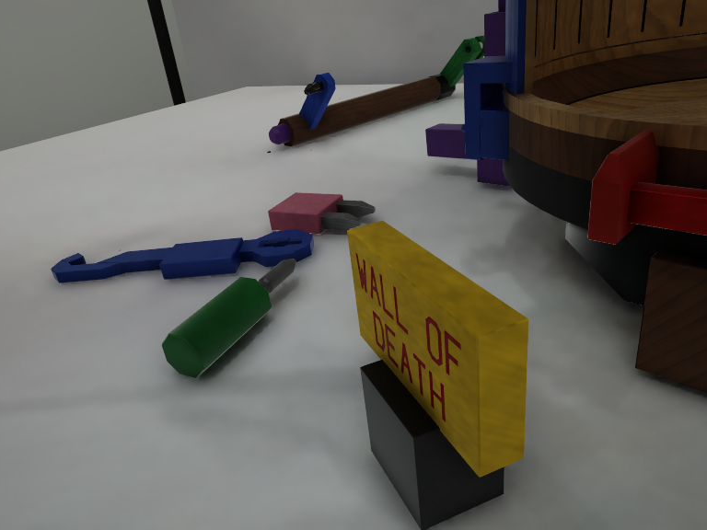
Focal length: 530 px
> Camera-to-long brown bar at (398,97) range? In centimetres, please. Number only.
52.8
> How far away from the viewer does the pink two-pronged block at (318,214) sit? In centimetres, please. Number only.
27.5
> Depth estimate for the sign at (440,419), please. In centimetres, please. Number only.
10.8
> farther from camera: the surface at (288,136) or the surface at (630,201)?
surface at (288,136)
> Please tell me the depth of the surface at (495,98) as seen from the camera. In centimetres, please. Number only.
20.6
> Figure out the depth difference between the surface at (694,39) and the closer surface at (675,121)
In centimetres, please. Number only.
12.9
> Of the surface at (411,507) and the surface at (473,422), which sits deeper in the scene?
surface at (411,507)
